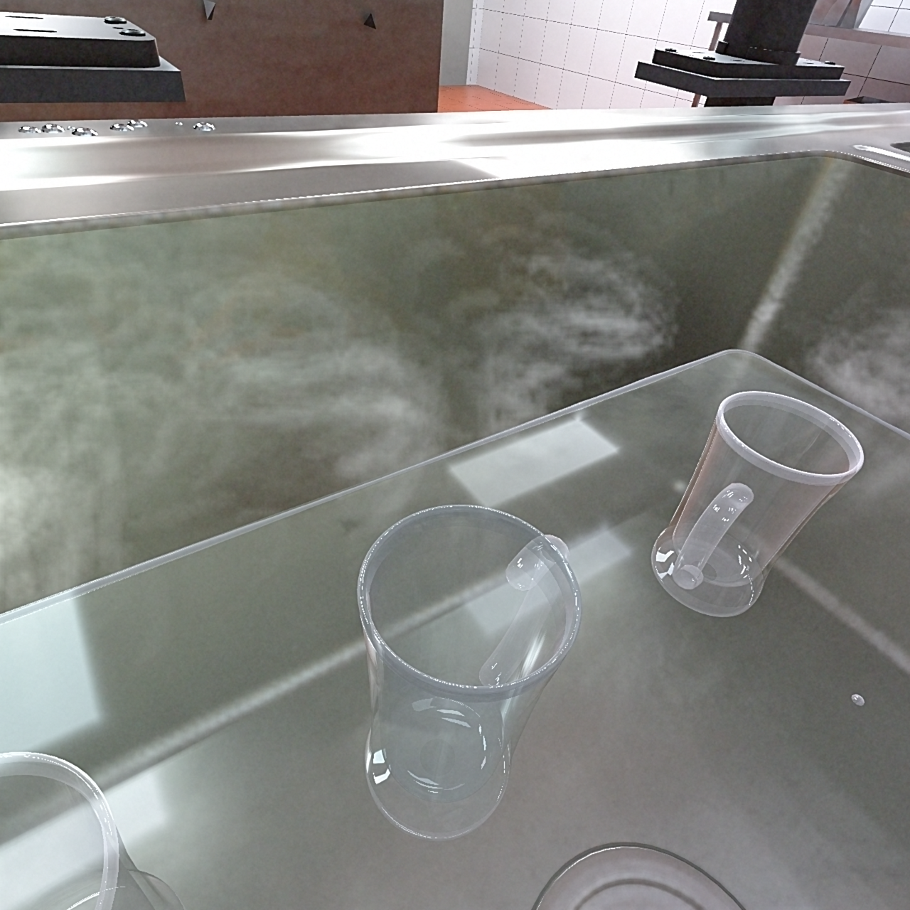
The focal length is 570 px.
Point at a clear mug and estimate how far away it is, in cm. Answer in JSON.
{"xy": [510, 696], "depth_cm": 16.8}
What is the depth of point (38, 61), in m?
0.232
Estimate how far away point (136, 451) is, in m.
0.182
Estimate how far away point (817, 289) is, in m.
0.333
